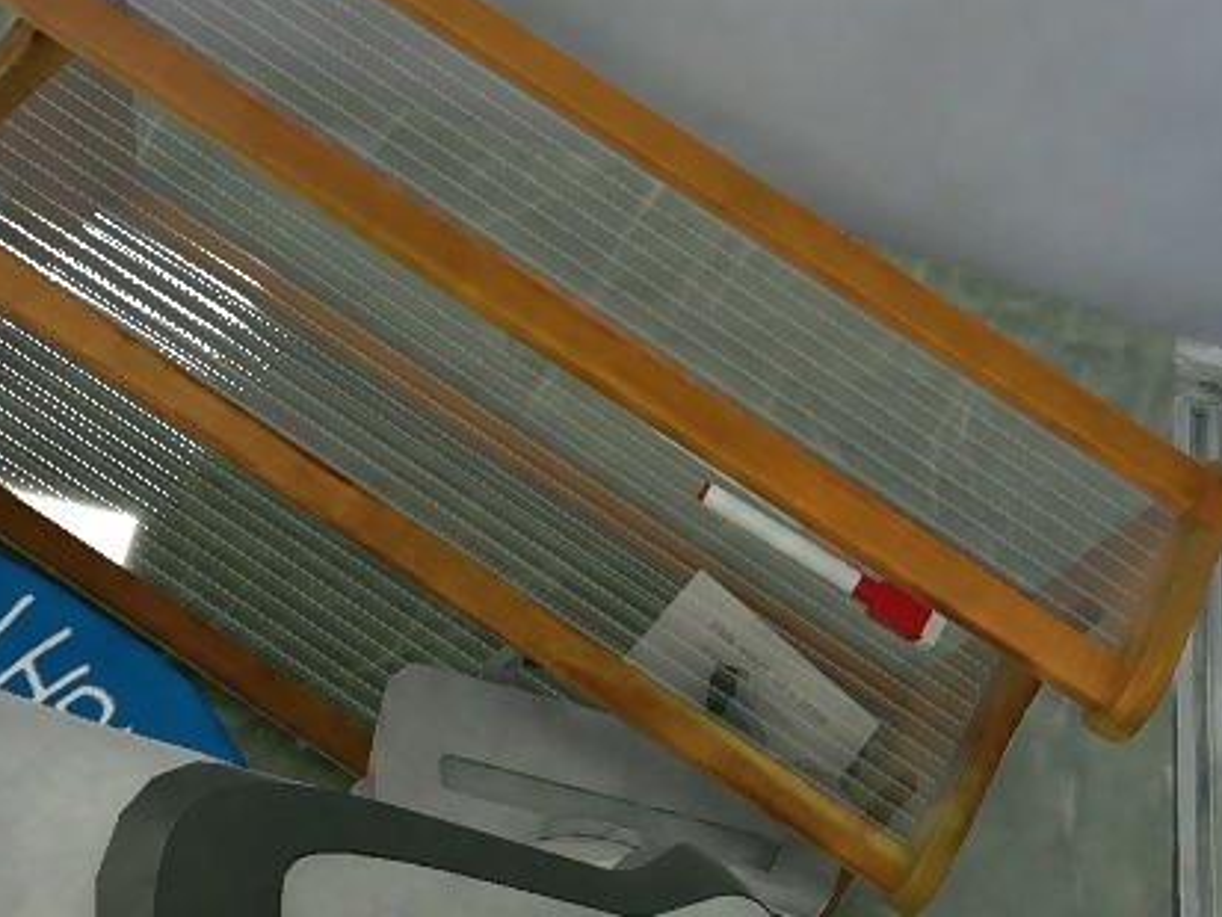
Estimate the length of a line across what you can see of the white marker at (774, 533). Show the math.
Real size ≈ 7.3 cm
Edge pixels: (701, 489), (855, 583)
Size in the image = √((855 - 701)² + (583 - 489)²) = 180 px
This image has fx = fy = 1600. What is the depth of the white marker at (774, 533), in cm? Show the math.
Depth = focal length · real size / size in the image = 1600 · 7.3 / 180 = 64.9 cm
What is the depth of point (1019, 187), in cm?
88.7
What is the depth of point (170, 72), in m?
0.528
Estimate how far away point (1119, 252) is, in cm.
92.4
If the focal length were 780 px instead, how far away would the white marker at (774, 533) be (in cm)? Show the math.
Depth = focal length · real size / size in the image = 780 · 7.3 / 180 = 31.6 cm
